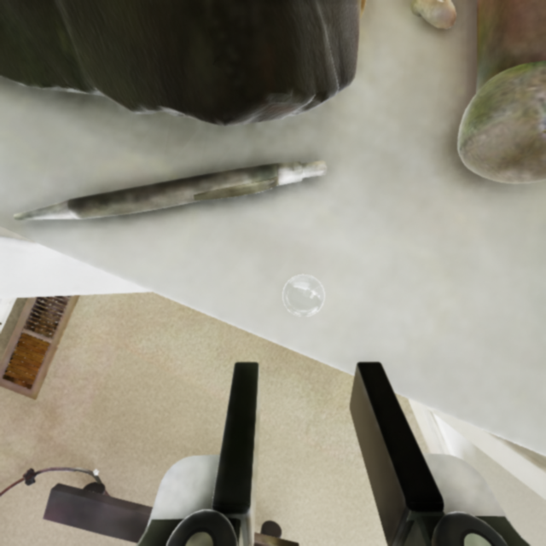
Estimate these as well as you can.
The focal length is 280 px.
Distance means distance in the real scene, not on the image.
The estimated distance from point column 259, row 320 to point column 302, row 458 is 83.4 cm.
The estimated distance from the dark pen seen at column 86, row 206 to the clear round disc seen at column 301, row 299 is 10.1 cm.
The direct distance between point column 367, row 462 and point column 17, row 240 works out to 15.9 cm.
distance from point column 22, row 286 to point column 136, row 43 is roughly 12.7 cm
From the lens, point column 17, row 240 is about 12.4 cm away.
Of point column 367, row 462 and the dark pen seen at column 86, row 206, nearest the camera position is point column 367, row 462.
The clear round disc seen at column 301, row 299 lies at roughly 12.5 cm from the camera.
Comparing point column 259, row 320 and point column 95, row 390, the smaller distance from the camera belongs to point column 259, row 320.
